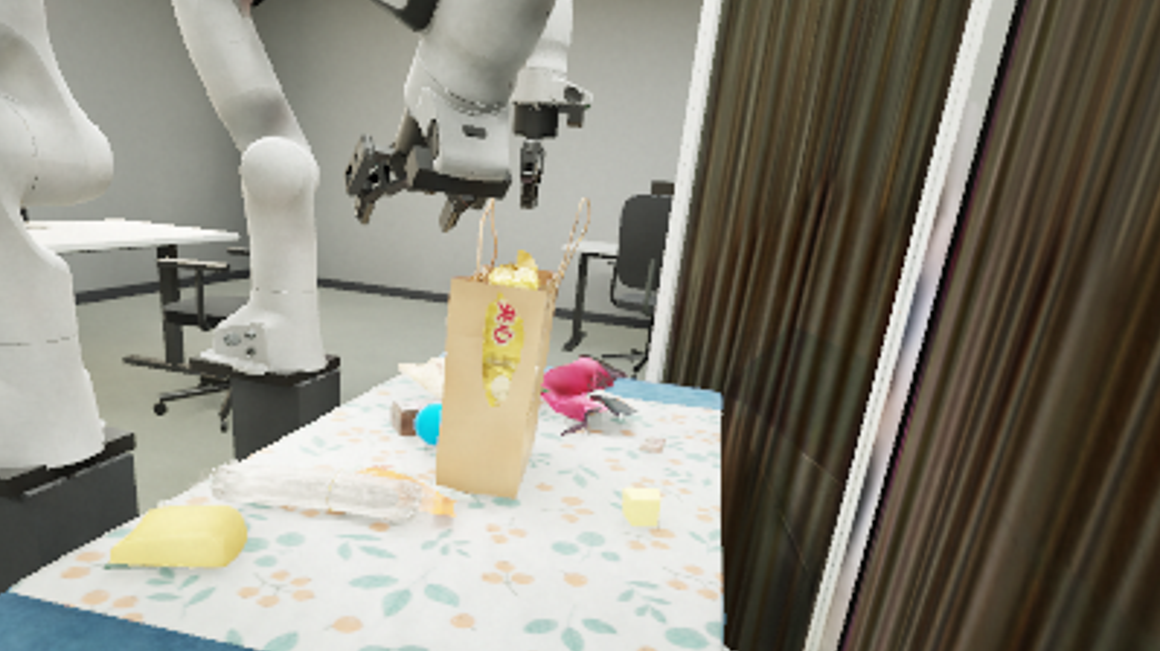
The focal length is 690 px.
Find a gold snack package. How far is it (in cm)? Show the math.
Position in the image: (501, 315)
Endpoints: (502, 293), (502, 401)
Apparent size = 401 − 293 = 108 px
Real size ≈ 12.5 cm
Depth = focal length × real size / apparent size = 690 × 12.5 / 108 = 79.9 cm
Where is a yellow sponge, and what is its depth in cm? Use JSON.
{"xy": [228, 536], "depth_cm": 65.6}
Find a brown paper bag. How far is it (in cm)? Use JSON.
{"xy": [489, 466], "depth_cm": 84.1}
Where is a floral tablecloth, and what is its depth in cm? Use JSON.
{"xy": [452, 585], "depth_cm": 65.5}
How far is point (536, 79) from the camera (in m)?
1.083
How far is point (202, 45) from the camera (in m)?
1.061
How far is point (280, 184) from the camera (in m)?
1.074
